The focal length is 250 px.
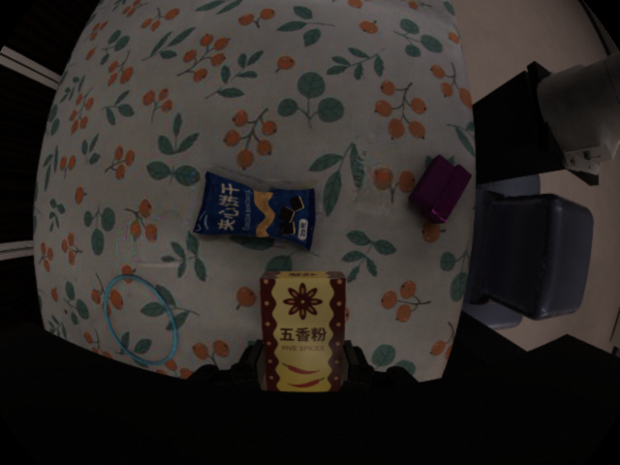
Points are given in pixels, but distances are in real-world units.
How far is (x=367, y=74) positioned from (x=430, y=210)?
0.567ft

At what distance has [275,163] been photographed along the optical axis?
0.818 feet

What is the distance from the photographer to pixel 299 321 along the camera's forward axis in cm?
15.8

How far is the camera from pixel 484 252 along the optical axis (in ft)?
1.34

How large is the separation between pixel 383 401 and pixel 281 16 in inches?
14.74

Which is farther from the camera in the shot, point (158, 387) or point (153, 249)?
point (153, 249)

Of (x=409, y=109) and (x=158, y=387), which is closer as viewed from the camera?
(x=158, y=387)

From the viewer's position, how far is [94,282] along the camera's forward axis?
0.842 ft

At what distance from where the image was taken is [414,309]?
0.26m

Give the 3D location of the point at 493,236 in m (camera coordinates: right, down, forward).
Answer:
(0.354, 0.008, 0.386)

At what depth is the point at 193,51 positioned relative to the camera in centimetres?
24.0

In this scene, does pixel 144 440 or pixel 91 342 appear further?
pixel 91 342

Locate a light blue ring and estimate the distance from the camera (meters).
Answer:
[160, 296], 0.252 meters

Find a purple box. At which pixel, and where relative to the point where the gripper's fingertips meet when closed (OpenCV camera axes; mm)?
(438, 194), offset (133, -127, 57)

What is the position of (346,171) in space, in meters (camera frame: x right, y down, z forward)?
(0.038, -0.063, 0.249)

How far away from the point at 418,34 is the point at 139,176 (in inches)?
16.16

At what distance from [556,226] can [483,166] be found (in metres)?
0.24

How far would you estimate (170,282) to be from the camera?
0.837 ft

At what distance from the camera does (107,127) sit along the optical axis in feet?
0.80

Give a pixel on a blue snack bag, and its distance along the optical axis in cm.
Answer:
(242,207), 22.8 cm
